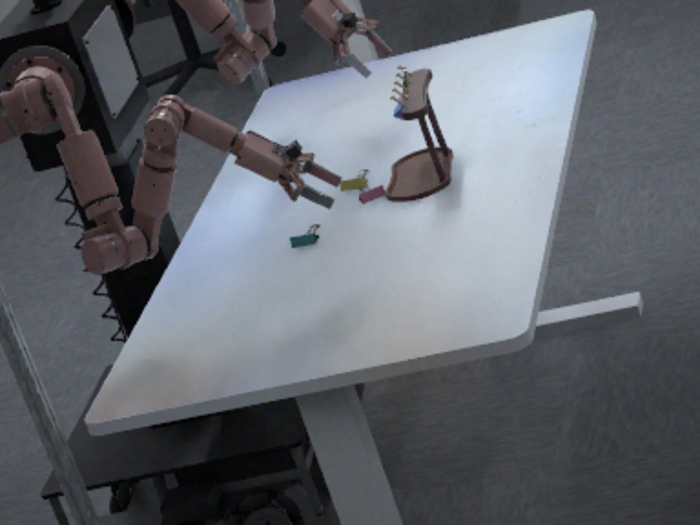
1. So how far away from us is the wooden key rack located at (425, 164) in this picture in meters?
4.44
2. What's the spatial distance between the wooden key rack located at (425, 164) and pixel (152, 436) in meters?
0.81
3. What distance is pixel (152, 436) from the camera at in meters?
4.62
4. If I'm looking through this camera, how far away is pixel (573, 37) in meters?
4.88
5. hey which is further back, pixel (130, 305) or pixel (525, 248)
pixel (130, 305)
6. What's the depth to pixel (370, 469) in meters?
3.87
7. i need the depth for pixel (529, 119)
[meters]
4.50
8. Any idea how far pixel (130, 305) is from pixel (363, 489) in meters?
0.87
